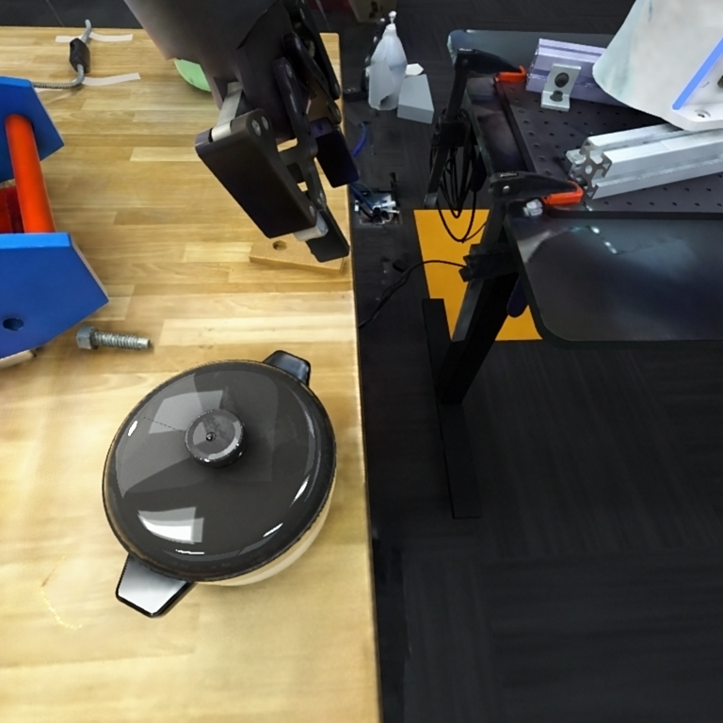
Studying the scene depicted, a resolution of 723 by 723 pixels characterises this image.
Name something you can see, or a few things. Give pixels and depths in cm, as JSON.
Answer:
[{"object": "black pot lid", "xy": [263, 466], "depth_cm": 22.3}, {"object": "black switch", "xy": [78, 56], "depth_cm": 56.9}, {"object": "grey bolt", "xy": [85, 337], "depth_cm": 33.3}]

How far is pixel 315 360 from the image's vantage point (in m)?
0.352

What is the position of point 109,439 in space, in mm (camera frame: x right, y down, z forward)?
(-181, 56, 308)

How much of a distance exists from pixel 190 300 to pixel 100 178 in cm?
21.4

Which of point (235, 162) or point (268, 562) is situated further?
point (268, 562)

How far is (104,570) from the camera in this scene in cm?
26.3

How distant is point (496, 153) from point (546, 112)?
0.107 meters

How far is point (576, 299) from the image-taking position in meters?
0.399

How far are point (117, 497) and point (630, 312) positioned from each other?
1.395 feet

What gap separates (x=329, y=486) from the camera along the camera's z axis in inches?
9.08

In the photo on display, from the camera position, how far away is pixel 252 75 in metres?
0.182

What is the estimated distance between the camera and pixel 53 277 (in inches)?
11.70

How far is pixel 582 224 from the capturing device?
0.456 meters

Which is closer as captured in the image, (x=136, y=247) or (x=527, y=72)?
(x=136, y=247)

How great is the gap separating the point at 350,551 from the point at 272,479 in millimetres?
91

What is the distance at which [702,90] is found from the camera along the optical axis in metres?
0.436

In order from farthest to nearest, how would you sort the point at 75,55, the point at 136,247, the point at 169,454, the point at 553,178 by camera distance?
1. the point at 75,55
2. the point at 553,178
3. the point at 136,247
4. the point at 169,454

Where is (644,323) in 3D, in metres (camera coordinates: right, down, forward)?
(0.255, -0.034, 0.388)
